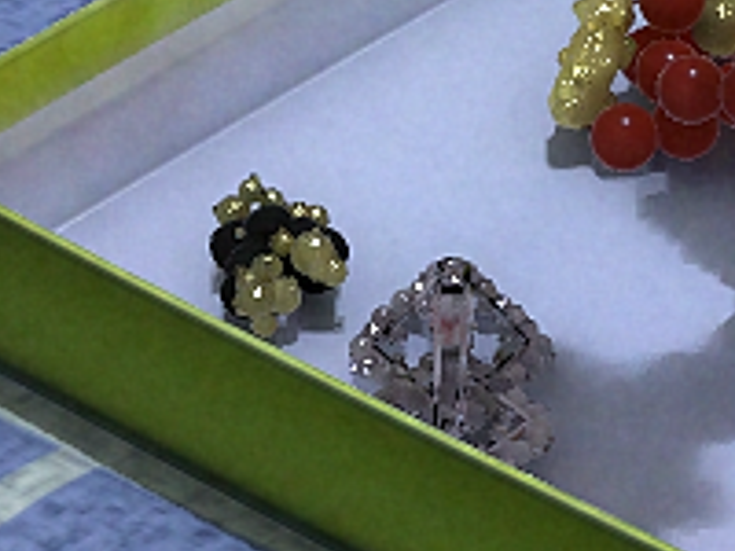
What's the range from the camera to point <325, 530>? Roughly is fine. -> 43 cm.
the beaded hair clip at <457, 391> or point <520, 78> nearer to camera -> The beaded hair clip at <457, 391>.
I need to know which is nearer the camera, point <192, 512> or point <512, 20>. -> Point <192, 512>.
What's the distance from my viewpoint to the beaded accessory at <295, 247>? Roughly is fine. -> 47 cm.
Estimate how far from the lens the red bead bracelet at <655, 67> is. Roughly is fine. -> 51 cm.
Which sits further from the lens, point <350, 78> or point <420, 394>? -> Point <350, 78>.
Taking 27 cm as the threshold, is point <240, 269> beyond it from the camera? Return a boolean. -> True
